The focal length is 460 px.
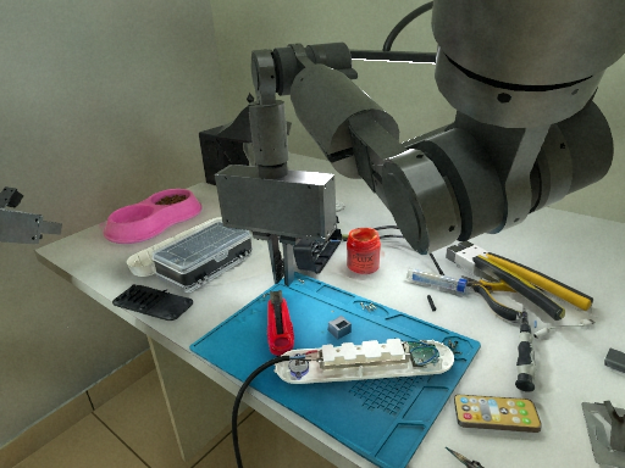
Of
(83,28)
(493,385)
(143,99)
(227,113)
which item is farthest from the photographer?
(227,113)

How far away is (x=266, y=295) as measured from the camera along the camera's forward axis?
0.733m

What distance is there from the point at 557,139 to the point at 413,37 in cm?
89.5

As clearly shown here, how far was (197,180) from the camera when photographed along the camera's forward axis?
1.619m

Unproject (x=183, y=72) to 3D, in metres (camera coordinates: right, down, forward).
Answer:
(-0.411, -0.516, 1.465)

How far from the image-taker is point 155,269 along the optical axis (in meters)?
0.807

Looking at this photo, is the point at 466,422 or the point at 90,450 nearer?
the point at 466,422

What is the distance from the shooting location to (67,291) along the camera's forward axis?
1354 millimetres

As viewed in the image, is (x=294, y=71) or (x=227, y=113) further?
(x=227, y=113)

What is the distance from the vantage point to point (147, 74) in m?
1.371

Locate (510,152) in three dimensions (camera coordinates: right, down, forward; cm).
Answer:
(12.2, -5.0, 28.3)

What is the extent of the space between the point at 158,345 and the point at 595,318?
3.078 feet

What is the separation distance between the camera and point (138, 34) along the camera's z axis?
131.9 centimetres

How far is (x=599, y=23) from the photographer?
187 mm

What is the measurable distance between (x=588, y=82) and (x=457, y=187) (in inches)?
4.23

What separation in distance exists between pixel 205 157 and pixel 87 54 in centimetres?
44.6

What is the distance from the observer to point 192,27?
144.7 cm
